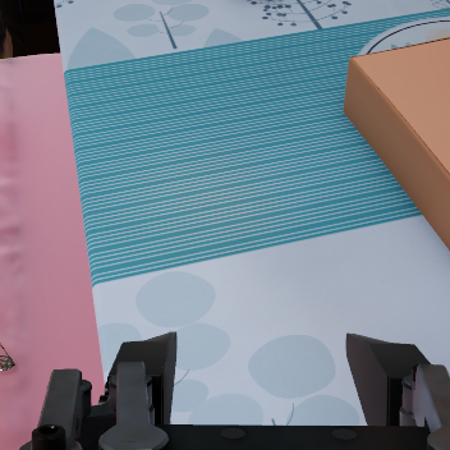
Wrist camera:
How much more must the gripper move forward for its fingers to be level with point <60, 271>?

400 mm ahead.

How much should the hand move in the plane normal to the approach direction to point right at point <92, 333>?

It's 112 mm to the left and 107 mm down.

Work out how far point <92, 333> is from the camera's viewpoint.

It's roughly 592 mm from the lens.

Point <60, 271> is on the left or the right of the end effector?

I'm going with left.

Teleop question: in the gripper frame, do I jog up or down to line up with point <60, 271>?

In gripper coordinates, the vertical direction toward point <60, 271> is down.

